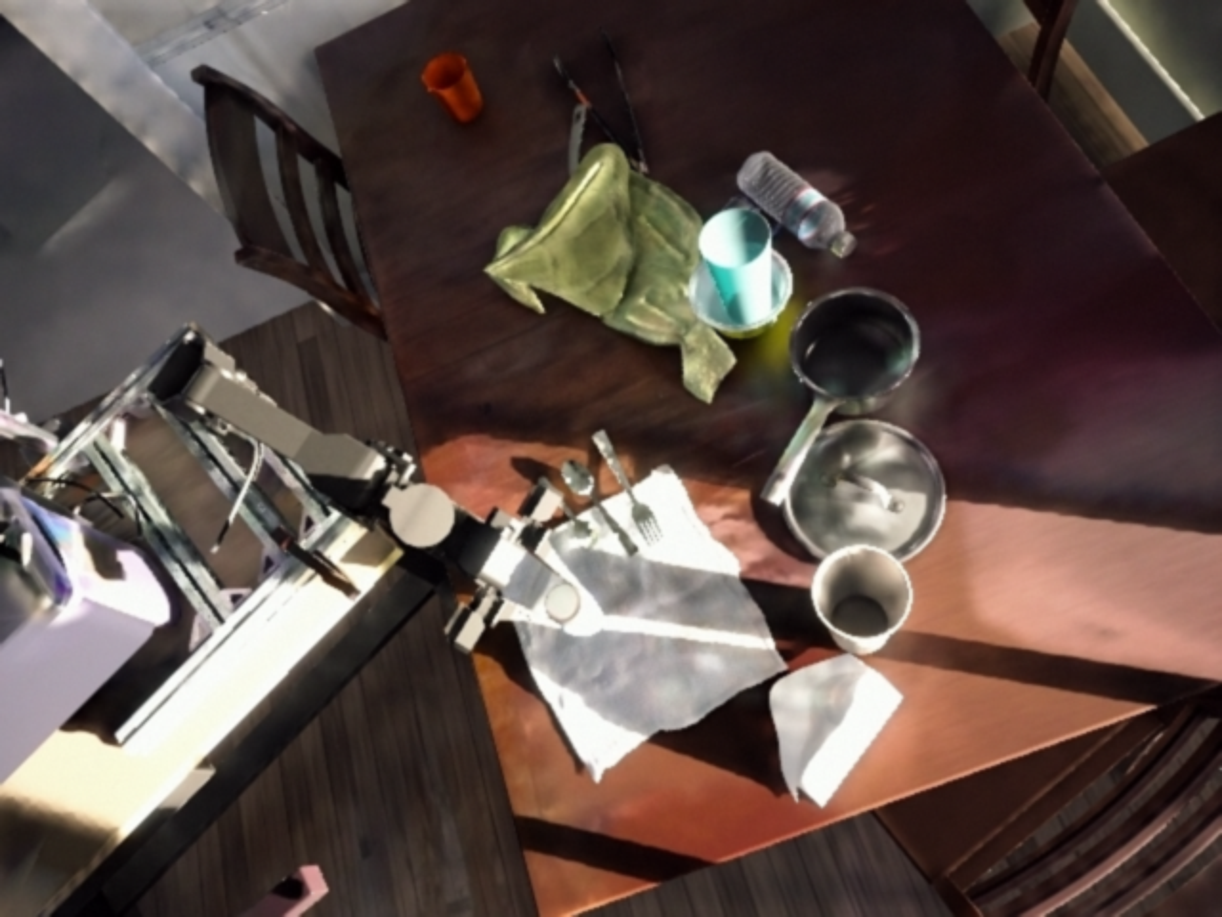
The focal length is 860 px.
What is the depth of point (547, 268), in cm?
123.7
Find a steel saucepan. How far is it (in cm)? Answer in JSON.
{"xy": [863, 335], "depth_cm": 113.4}
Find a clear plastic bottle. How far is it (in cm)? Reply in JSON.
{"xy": [804, 222], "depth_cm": 115.5}
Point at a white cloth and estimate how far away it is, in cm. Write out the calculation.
Location: (709, 640)
Edges: (534, 679), (736, 558)
Span in the image = √((736 − 534)² + (679 − 558)²) = 235 px
True span ≈ 29.5 cm
Distance = focal length × true span ÷ span in the image = 860 × 29.5 ÷ 235 = 108.0 cm
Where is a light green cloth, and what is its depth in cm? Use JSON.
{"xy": [625, 218], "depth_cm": 122.3}
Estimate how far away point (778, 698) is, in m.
1.00
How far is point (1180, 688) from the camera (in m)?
0.91
